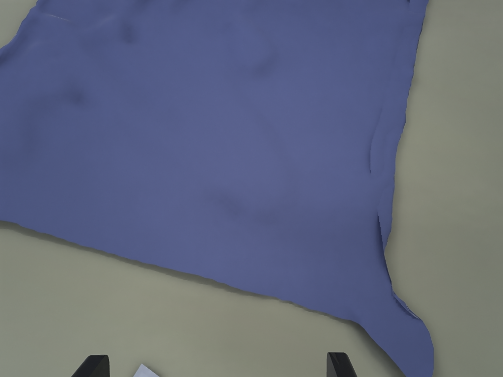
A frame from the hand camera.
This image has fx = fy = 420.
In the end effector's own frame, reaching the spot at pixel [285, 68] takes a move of 1.7 inches to the right, 6.6 inches up and 11.9 inches forward.
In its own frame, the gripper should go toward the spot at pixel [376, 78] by 5.4 inches to the right and 6.1 inches up.
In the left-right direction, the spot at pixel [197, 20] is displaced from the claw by 2.2 inches to the left.
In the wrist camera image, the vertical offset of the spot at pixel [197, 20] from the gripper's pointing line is 9.2 inches up.
